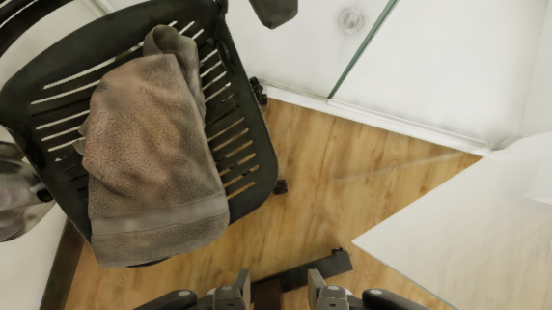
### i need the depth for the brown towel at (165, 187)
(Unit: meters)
0.511 m from the camera.

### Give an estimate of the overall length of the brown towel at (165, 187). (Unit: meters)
About 0.366 m.

